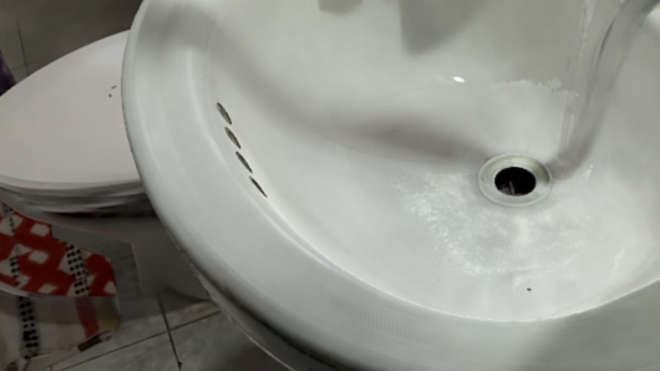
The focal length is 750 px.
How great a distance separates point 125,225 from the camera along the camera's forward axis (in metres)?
1.133

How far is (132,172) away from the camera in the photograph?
41.51 inches

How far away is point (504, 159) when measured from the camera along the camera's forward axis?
2.007 ft

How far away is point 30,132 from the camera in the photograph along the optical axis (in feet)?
3.728

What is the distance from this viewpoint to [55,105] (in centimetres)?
117.4

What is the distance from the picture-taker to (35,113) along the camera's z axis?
3.822 feet

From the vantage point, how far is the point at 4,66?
159.6 centimetres

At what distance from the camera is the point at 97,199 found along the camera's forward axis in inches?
42.76
